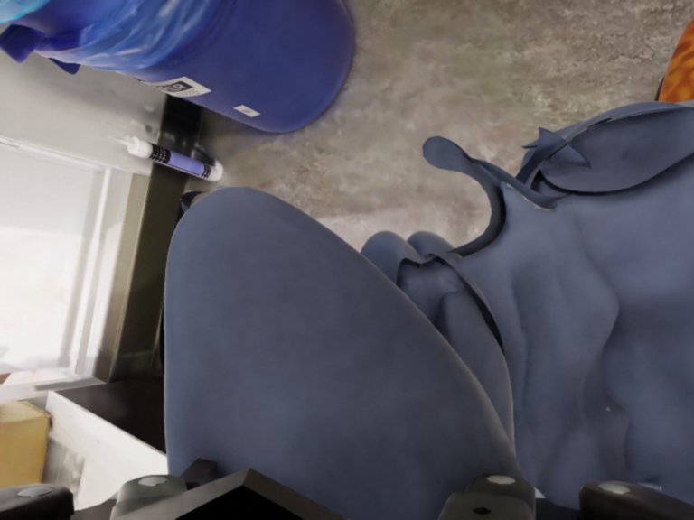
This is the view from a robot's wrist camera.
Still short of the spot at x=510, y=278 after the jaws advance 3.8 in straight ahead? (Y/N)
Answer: N
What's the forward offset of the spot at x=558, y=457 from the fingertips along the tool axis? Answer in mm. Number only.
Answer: 61
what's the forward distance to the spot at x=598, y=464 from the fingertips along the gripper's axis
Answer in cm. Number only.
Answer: 7.6
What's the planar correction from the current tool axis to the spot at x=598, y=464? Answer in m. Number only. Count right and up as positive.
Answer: +0.109, -0.016
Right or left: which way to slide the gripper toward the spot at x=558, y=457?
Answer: right
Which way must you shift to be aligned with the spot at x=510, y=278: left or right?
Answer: right
